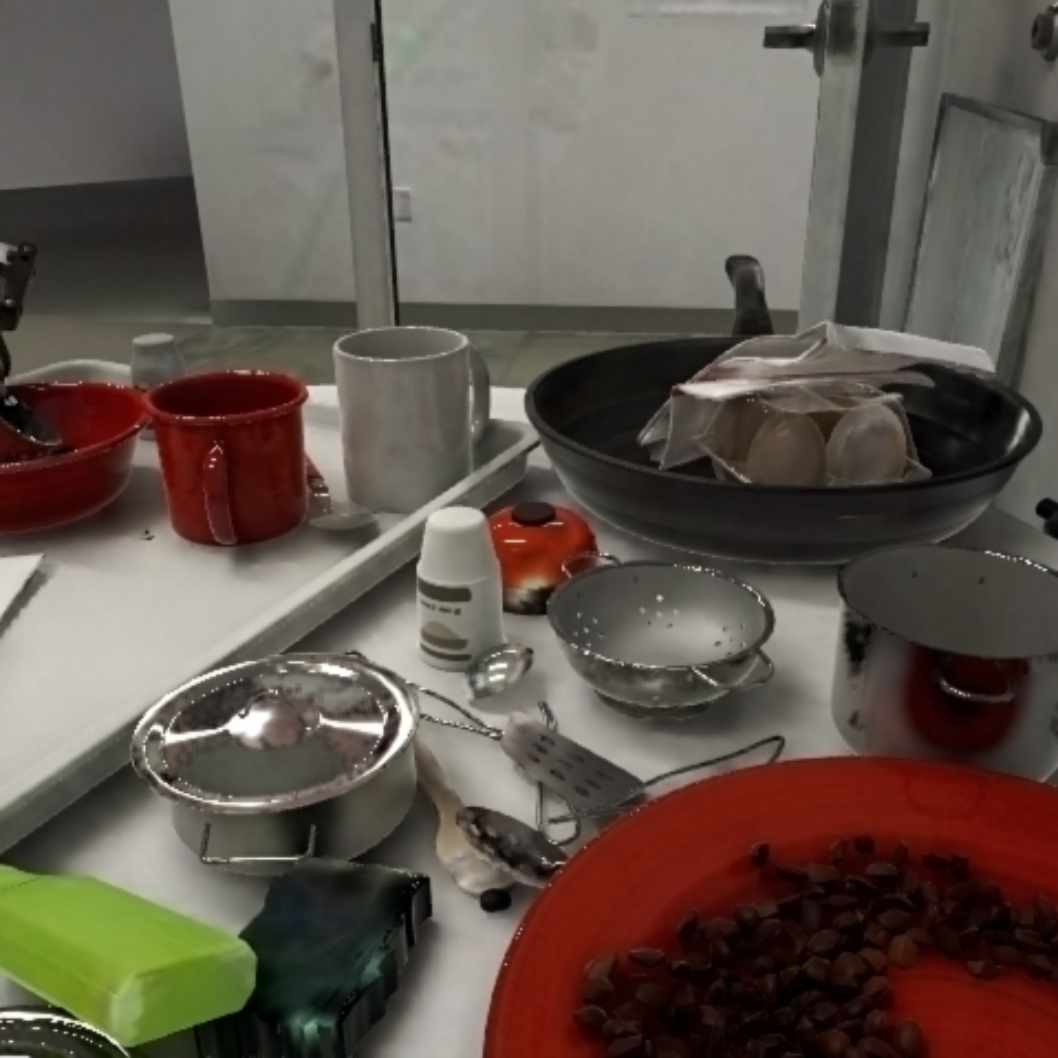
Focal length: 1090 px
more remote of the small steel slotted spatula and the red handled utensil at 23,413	The red handled utensil
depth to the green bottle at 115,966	28.1 centimetres
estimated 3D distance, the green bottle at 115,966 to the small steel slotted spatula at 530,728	19.8 centimetres
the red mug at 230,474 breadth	7.9 centimetres
